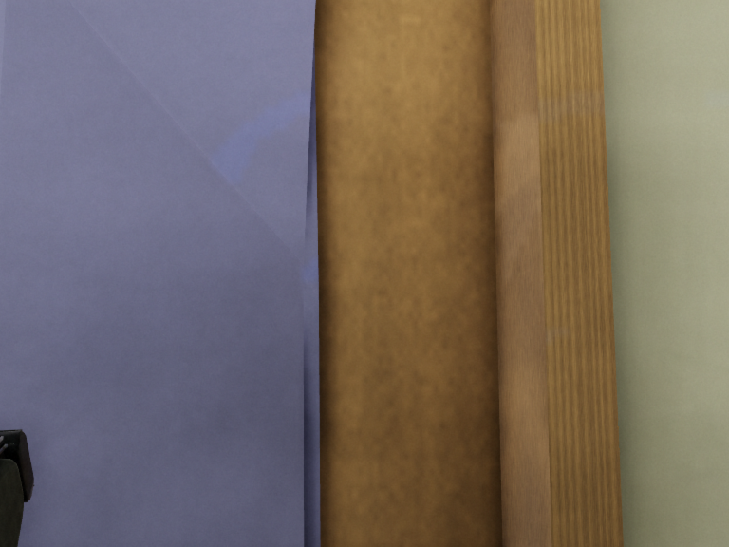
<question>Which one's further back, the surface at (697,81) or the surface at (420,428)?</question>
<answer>In terms of distance to the camera, between the surface at (697,81) and the surface at (420,428) the larger belongs to the surface at (697,81).</answer>
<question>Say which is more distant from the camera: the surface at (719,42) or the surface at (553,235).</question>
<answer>Between the surface at (719,42) and the surface at (553,235), the more distant from the lens is the surface at (719,42).</answer>
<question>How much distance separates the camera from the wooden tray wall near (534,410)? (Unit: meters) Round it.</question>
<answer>The scene depth at the wooden tray wall near (534,410) is 0.13 meters.</answer>
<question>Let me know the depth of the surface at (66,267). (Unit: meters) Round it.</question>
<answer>The z-distance from the camera to the surface at (66,267) is 0.13 meters.</answer>
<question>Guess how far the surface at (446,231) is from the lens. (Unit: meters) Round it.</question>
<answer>From the lens, the surface at (446,231) is about 0.15 meters away.</answer>
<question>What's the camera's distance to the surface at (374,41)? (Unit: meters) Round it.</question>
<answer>The camera sees the surface at (374,41) at a depth of 0.15 meters.</answer>
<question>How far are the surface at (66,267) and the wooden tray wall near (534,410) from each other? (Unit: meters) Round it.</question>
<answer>Going straight from the surface at (66,267) to the wooden tray wall near (534,410) covers 0.05 meters.</answer>
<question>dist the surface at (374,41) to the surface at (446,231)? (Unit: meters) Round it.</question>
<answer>The distance of the surface at (374,41) from the surface at (446,231) is about 0.03 meters.</answer>
